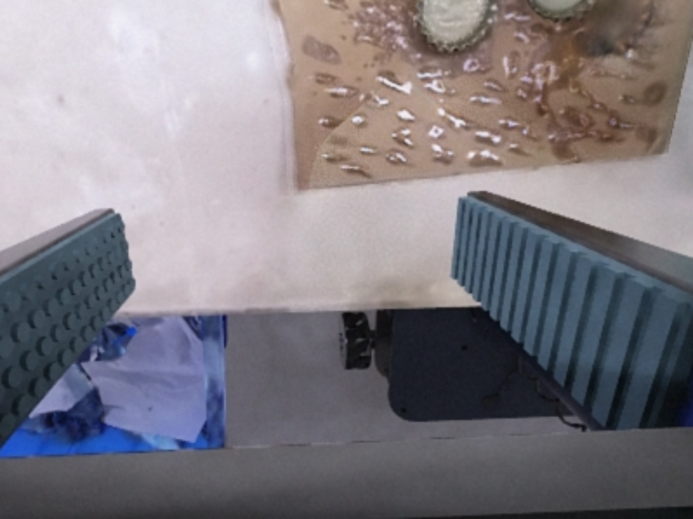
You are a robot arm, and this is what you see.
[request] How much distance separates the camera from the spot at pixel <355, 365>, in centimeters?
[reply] 96.0
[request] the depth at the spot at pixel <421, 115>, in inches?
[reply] 6.8
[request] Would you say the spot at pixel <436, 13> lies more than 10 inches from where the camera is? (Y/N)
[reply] N
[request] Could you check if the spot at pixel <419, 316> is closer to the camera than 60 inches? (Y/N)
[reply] Y
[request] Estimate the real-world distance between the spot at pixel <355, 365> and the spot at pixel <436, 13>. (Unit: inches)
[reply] 34.5
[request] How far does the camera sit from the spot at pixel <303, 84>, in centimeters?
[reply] 16.0
